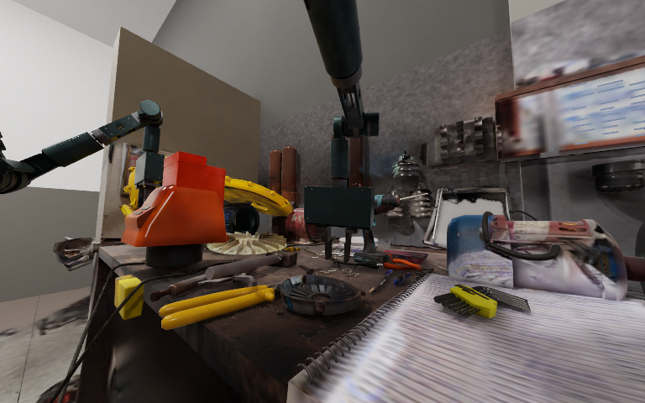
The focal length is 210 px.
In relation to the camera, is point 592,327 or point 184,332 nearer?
point 592,327

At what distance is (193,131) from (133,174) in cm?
40.6

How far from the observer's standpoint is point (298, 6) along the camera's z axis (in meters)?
1.231

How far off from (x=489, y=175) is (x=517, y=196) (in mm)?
90

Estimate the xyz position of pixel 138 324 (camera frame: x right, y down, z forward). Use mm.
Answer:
(-771, 517, 865)

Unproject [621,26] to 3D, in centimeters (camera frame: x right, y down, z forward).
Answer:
(70.9, -41.5, 48.8)

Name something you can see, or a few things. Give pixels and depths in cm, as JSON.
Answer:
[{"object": "beige fan impeller", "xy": [258, 246], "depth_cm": 69.5}, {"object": "black power cord", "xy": [119, 307], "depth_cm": 32.5}, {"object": "orange plastic housing", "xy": [183, 235], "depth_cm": 41.2}, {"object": "black round fan cover", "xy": [341, 303], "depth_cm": 24.4}]

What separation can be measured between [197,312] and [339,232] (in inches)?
29.73

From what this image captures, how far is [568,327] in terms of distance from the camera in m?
0.171

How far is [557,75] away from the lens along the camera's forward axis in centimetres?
54.6

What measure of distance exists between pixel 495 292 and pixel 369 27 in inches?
44.53

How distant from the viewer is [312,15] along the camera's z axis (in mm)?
216

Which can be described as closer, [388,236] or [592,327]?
[592,327]

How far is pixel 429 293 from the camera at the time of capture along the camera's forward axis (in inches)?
9.91

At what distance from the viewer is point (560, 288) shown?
233mm

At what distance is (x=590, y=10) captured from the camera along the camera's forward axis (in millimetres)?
519

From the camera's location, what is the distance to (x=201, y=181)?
0.461 meters

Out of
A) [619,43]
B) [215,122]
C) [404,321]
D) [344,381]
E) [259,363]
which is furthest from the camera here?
[215,122]
